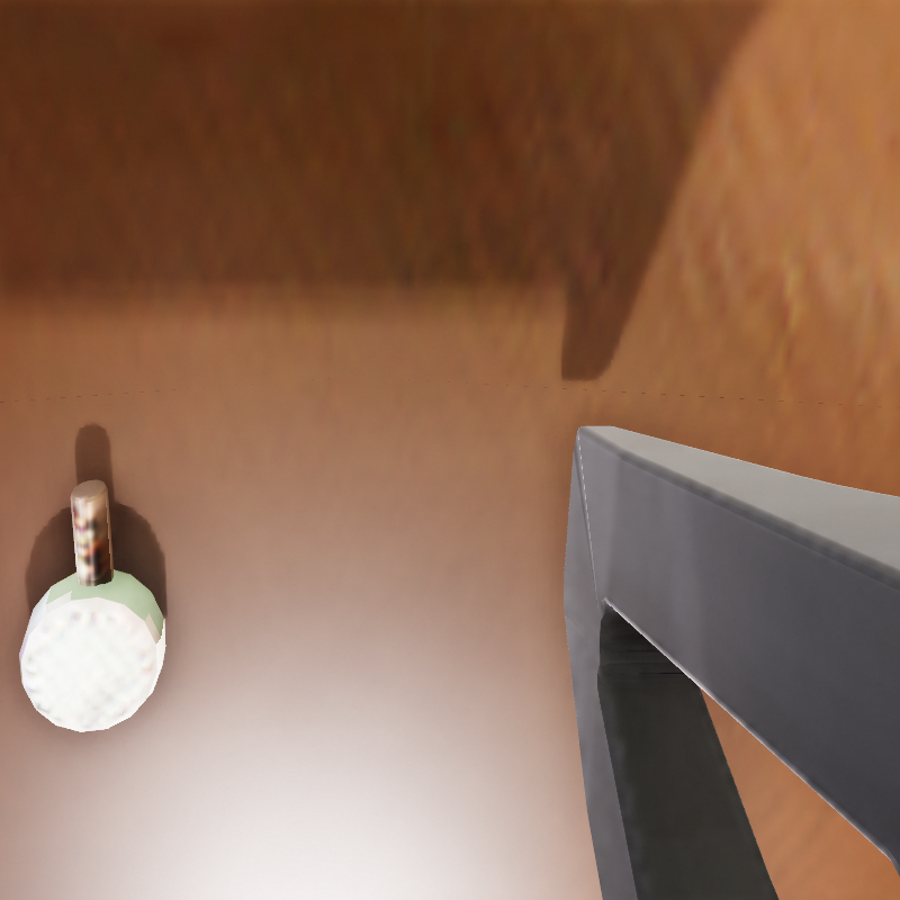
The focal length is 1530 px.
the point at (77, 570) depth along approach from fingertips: 0.3 in
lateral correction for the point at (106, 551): left
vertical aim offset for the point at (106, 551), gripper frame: 0.2 in down
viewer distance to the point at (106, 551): 4.6 in
